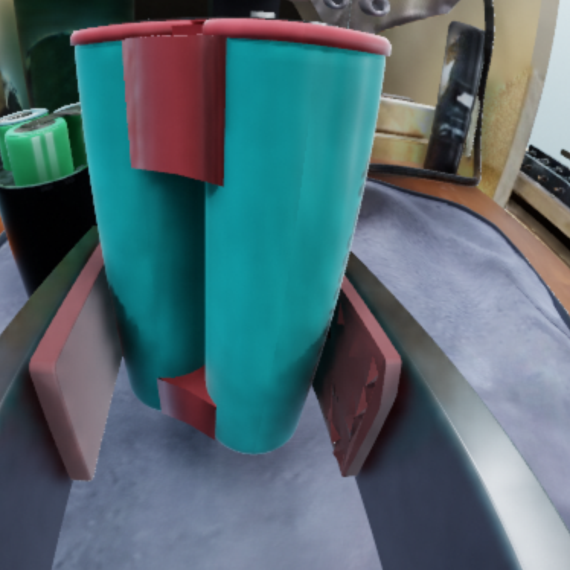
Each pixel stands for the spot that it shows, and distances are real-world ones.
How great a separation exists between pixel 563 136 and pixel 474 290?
1.541m

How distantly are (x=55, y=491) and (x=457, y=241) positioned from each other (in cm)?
20.7

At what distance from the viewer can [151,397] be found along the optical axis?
0.067 m

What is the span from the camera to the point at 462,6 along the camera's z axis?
285 mm

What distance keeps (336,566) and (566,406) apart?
10.7cm

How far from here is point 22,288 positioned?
0.122 metres

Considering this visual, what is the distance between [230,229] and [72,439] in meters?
0.031

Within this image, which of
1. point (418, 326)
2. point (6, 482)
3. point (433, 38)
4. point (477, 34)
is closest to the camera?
point (6, 482)

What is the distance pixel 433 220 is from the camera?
0.212 metres

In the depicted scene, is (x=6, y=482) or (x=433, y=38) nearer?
(x=6, y=482)

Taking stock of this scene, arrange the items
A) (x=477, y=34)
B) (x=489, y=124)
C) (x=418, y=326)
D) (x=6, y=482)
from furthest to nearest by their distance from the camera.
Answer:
(x=489, y=124) > (x=477, y=34) > (x=418, y=326) > (x=6, y=482)

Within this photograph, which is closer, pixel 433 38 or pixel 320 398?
pixel 320 398

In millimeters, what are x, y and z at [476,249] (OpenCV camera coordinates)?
(104, -20, 194)

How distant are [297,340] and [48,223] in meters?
0.080

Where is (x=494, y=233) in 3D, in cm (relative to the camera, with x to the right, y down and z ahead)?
(13.0, -3.2, 21.6)

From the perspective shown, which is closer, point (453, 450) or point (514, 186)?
point (453, 450)

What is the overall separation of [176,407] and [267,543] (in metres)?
0.039

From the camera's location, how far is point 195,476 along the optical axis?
82 mm

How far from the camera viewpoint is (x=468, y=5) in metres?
0.277

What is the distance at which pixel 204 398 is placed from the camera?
0.201ft

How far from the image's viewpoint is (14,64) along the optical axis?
276 millimetres

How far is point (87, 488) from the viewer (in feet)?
0.239

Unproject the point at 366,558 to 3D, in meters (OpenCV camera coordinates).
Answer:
(0.022, 0.060, 0.072)
